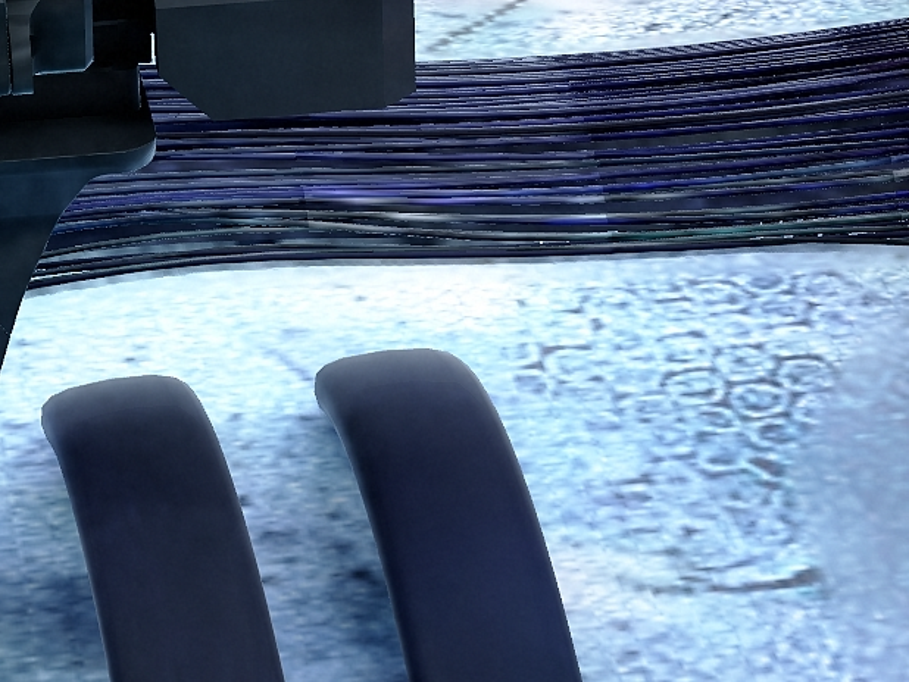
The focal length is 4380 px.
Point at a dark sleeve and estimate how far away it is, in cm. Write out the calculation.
Pixel: (455, 587)
Edge pixels: (376, 547), (530, 497)
Apparent span = √((530 - 376)² + (547 - 497)²) = 162 px
Real span ≈ 2.6 cm
Depth = focal length · real span / apparent span = 4380 · 2.6 / 162 = 70.3 cm
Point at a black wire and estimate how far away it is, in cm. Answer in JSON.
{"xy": [508, 130], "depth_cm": 79.7}
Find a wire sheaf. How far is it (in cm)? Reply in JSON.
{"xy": [250, 185], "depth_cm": 78.9}
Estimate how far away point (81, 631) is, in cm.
69.0
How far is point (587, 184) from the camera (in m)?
0.794
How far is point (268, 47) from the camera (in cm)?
64.1
